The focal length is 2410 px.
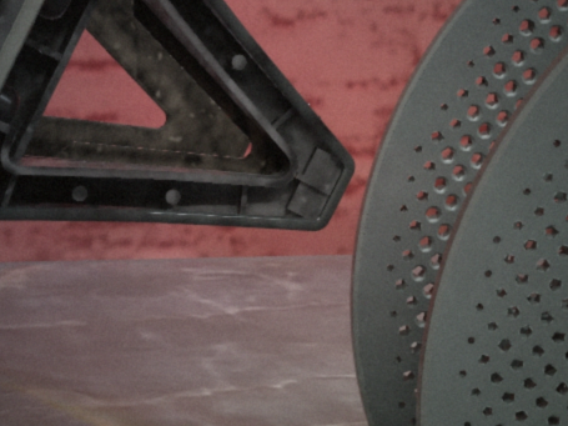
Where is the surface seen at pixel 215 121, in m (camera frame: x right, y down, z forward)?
(-0.013, -0.018, 0.473)

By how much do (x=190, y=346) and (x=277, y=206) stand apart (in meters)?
0.34

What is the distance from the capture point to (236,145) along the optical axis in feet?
1.56

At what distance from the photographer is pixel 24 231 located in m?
0.86

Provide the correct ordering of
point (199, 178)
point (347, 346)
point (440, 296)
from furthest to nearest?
point (347, 346)
point (440, 296)
point (199, 178)

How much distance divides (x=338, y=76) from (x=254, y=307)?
11.3cm

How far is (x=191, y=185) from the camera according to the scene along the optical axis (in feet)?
1.37

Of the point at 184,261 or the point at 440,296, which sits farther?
the point at 184,261

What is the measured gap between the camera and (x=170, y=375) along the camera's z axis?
2.394 ft

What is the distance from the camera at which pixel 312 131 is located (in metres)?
0.42

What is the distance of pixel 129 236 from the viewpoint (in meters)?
0.87

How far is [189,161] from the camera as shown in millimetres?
417

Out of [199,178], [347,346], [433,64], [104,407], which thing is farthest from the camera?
[347,346]

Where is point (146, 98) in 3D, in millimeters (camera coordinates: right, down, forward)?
(-49, -41, 856)

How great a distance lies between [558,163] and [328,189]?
4.3 centimetres

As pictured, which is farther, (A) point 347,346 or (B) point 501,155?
(A) point 347,346

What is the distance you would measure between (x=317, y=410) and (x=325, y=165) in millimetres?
293

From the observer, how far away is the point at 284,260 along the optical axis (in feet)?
2.80

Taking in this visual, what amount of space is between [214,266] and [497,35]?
358 mm

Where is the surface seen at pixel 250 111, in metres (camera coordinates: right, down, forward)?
(-0.006, -0.017, 0.413)

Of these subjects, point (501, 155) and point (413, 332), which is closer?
point (501, 155)

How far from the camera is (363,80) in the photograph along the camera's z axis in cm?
87.5

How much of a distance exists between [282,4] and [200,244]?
9.3cm
